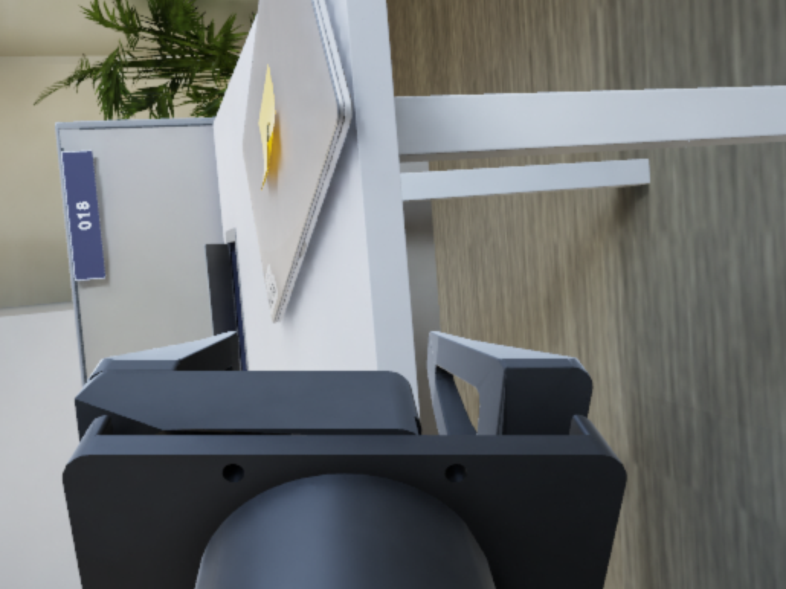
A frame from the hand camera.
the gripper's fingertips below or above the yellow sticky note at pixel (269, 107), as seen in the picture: Below
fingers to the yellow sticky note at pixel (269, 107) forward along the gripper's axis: 34.9 cm
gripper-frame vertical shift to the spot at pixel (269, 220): Down by 6.1 cm
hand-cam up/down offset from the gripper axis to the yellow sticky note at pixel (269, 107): Up by 4.1 cm
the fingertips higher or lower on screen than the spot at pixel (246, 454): Higher
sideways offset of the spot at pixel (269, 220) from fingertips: Left by 5.1 cm
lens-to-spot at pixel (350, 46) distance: 36.7 cm
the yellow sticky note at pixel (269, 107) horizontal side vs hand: Left
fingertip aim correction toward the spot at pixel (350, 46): Right by 1.3 cm, up by 9.3 cm
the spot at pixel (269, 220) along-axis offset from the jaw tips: 36.7 cm
